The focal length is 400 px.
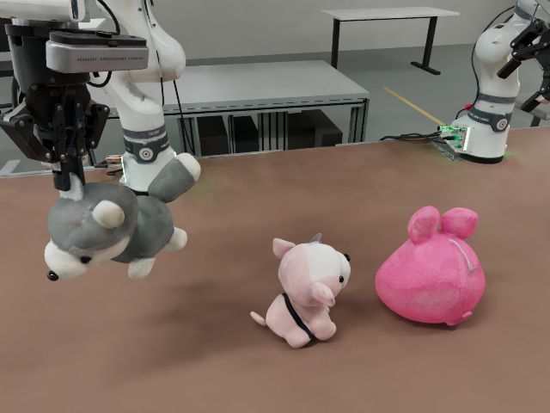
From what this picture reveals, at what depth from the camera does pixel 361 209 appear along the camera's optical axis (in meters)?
1.08

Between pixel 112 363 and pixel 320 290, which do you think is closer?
pixel 320 290

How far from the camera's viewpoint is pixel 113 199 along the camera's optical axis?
511 mm

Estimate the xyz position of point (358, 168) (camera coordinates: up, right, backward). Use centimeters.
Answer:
(12.1, 26.6, -128.5)

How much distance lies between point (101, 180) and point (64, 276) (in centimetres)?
80.8

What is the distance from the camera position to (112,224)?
489 mm

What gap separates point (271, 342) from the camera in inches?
27.91

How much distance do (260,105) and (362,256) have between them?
1.23 metres

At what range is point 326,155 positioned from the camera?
136.8cm

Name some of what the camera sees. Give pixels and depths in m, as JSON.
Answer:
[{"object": "pink toy", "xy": [418, 266], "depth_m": 0.691}]

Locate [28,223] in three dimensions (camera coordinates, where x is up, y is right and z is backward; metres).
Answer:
(-0.043, -0.631, -1.036)

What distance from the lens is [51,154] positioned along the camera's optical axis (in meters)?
0.46

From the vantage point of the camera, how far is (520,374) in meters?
0.65

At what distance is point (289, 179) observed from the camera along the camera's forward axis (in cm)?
122.6

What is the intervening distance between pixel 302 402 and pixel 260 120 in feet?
5.59

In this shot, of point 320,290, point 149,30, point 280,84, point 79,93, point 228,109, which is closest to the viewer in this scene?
point 79,93

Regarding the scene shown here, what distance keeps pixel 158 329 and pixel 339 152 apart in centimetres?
88.2

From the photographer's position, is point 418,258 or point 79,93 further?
point 418,258
